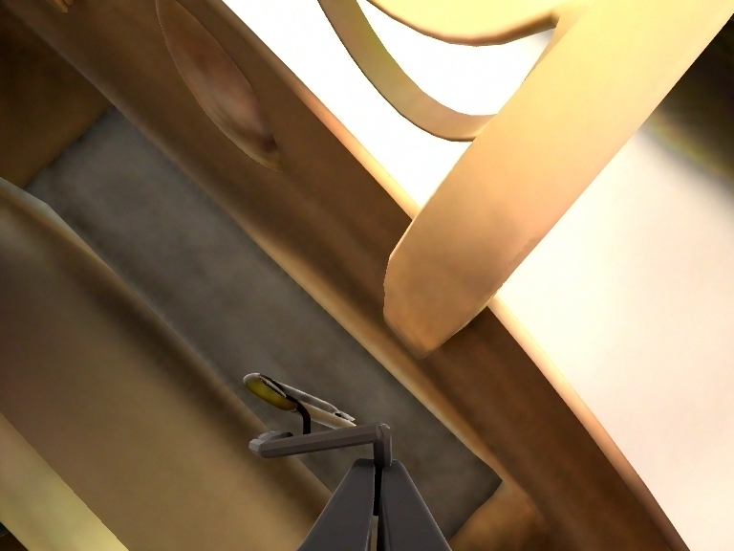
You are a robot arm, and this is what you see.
(1) Taking depth into account, what's the distance between the surface at x=348, y=485 and the surface at x=42, y=455? (in m)
Solution: Around 0.064 m
(2) Give me the range from the camera to the surface at x=565, y=54. (in m)
Solution: Around 0.078 m
(3) Which object has the greater depth, the surface at x=32, y=417 or the surface at x=406, y=2?
Solution: The surface at x=406, y=2
(4) Relative to the camera, is the surface at x=181, y=463 nearer than the surface at x=226, y=409?
Solution: Yes
(5) what is distance of the surface at x=42, y=455 to the camera
(in m)
Solution: Around 0.122 m
(6) Tell me the distance from the viewpoint to the surface at x=348, y=485. (in m)
Solution: Around 0.095 m
(7) distance the surface at x=565, y=54 and the surface at x=32, y=417
(in m)
Solution: Around 0.119 m
